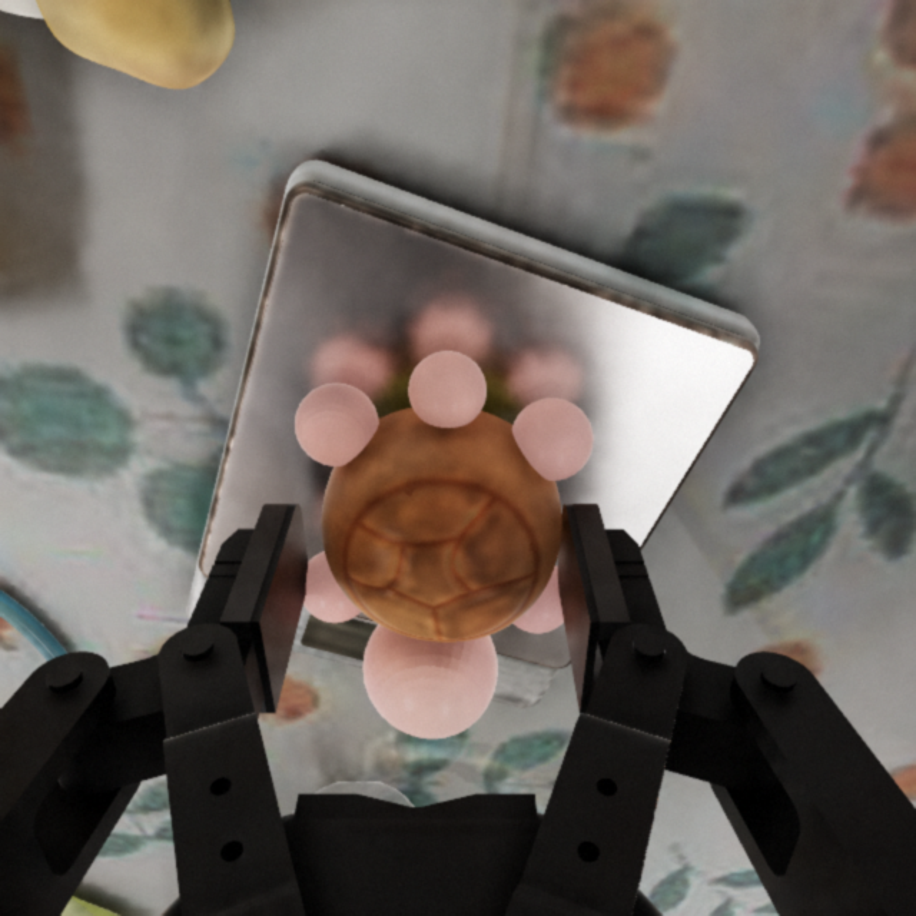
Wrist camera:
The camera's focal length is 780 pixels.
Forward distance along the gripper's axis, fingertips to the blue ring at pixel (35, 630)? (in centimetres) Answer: 3.0 cm
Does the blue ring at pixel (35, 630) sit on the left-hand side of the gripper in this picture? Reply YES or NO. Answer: YES
